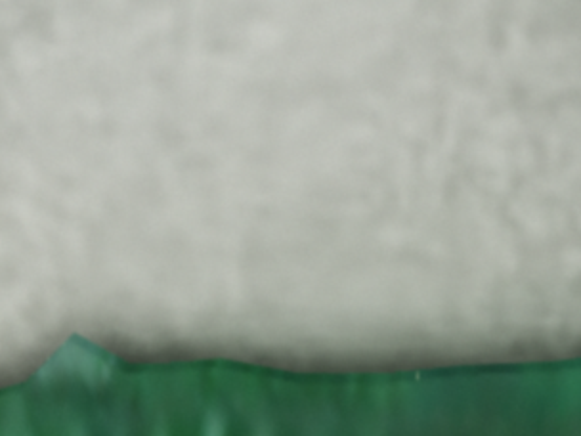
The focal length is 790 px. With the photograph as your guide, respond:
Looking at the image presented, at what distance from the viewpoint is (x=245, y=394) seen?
0.07 m

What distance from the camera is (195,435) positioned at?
7.2 cm

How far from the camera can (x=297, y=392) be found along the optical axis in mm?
70

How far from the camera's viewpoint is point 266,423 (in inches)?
2.76

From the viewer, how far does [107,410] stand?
76 mm

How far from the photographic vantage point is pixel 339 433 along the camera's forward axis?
68 mm
